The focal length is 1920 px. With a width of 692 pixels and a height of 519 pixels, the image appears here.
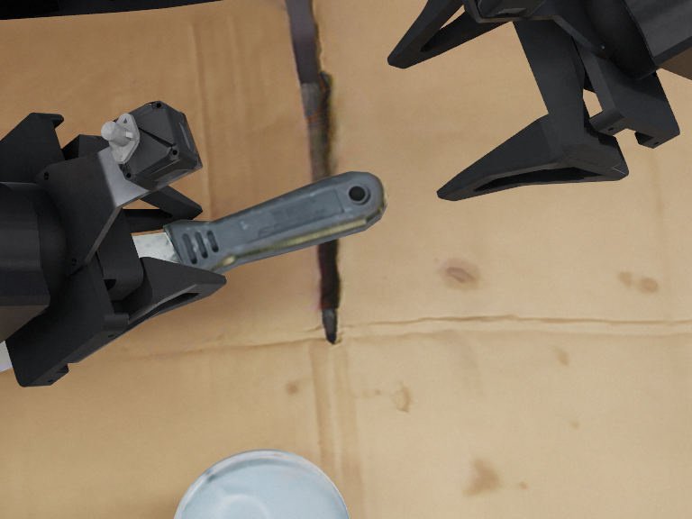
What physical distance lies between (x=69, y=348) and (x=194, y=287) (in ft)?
0.253

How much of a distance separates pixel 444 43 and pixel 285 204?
104 millimetres

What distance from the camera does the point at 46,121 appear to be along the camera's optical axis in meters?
0.807

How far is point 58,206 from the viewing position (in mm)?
792

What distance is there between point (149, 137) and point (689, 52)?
21.9 cm

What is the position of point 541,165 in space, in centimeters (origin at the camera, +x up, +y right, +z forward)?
(3.9, 8.1, 79.4)

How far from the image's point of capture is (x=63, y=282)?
2.602 feet

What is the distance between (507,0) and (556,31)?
2.72 inches

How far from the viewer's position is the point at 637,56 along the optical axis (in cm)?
79.2

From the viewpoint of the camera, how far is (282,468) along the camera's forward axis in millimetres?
908

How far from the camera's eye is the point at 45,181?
2.617 ft

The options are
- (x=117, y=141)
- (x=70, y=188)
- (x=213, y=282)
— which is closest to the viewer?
(x=117, y=141)

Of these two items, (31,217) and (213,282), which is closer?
(31,217)

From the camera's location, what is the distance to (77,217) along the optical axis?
783 millimetres

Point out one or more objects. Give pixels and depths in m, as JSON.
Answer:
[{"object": "putty knife", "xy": [318, 212], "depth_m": 0.885}]

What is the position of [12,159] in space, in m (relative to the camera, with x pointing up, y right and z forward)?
(0.043, -0.142, 0.819)

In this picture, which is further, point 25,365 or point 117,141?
point 25,365

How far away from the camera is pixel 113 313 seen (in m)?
0.781
